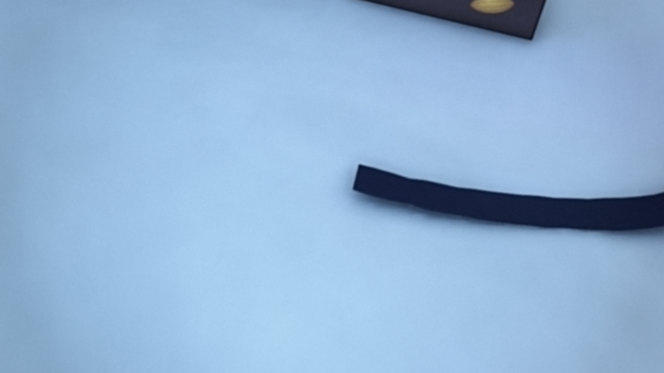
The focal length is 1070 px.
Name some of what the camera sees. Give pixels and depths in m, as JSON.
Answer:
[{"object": "dark thin strip", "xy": [656, 213], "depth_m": 0.280}]

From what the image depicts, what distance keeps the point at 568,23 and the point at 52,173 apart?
18.2 centimetres

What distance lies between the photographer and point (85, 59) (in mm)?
295

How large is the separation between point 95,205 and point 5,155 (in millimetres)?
28

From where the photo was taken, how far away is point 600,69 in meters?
0.337

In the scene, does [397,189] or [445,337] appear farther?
[397,189]

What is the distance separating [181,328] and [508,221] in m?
0.090

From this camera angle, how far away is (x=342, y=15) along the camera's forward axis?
335mm

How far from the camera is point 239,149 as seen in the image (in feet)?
0.911

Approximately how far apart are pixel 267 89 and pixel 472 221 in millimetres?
70

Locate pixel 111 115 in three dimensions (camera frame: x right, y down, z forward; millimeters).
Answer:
(-57, -19, 279)

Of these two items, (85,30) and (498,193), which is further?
(85,30)

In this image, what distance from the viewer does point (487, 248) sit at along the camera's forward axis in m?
0.265

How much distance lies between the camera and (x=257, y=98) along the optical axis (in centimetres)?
29.5

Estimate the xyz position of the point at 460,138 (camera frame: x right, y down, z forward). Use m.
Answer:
(0.036, -0.013, 0.297)

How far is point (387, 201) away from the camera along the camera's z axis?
0.892ft

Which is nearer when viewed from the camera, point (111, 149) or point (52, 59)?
point (111, 149)

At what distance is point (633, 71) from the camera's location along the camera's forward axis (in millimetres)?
340
